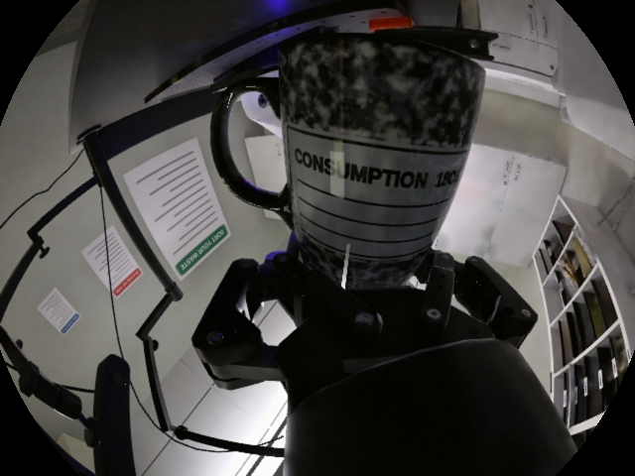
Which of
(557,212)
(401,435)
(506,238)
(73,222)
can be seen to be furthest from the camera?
(506,238)

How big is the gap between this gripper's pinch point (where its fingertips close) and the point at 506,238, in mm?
1867

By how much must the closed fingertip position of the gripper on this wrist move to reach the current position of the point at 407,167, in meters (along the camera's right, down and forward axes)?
(0.001, -0.021, -0.105)

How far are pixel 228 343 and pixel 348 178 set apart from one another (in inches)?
2.59

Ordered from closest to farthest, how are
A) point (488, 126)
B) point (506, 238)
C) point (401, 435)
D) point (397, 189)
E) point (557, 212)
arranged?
1. point (401, 435)
2. point (397, 189)
3. point (557, 212)
4. point (488, 126)
5. point (506, 238)

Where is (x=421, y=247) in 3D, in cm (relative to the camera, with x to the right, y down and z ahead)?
(4.5, 0.4, 9.4)

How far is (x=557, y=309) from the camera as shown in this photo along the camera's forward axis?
635mm

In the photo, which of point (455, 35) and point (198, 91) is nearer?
point (455, 35)

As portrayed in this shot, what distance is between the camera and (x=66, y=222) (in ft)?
2.625

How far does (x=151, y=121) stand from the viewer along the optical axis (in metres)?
0.464

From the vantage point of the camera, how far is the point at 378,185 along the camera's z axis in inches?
2.77

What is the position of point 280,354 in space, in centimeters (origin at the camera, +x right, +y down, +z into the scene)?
(-1.2, 3.7, 6.6)

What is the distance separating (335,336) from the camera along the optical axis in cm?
7.3

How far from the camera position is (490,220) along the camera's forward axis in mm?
1377

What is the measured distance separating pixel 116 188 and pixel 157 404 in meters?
0.463

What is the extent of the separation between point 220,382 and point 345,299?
0.186 feet

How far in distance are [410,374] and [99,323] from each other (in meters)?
1.931

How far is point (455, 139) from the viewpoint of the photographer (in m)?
0.061

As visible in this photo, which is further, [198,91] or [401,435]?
[198,91]

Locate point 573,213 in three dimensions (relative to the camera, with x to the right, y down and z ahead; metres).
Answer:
(1.127, -0.107, 0.561)

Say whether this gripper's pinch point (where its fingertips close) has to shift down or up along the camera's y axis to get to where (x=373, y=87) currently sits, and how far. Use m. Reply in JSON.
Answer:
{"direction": "up", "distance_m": 0.039}

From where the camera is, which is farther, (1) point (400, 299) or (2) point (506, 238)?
(2) point (506, 238)

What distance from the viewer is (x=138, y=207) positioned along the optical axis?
1.266 metres

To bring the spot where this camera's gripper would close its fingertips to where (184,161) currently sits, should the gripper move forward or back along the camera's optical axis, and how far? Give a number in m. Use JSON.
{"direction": "forward", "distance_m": 1.353}

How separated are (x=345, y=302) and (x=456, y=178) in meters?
0.062

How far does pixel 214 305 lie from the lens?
0.081 meters

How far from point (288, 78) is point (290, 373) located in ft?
0.307
